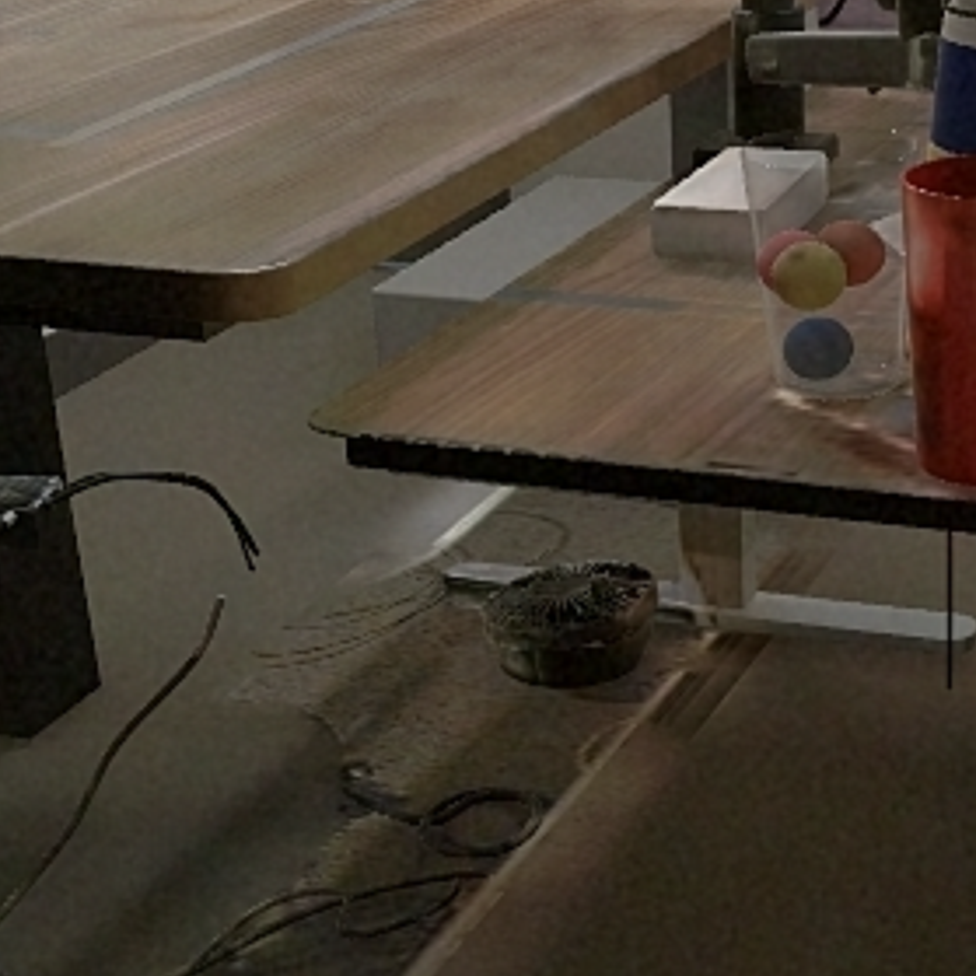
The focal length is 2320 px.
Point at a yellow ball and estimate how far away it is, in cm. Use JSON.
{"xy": [816, 274], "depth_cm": 103.0}
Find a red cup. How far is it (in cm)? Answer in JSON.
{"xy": [970, 250], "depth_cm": 93.5}
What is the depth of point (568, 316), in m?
1.227
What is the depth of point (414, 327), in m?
3.128
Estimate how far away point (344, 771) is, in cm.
247.1
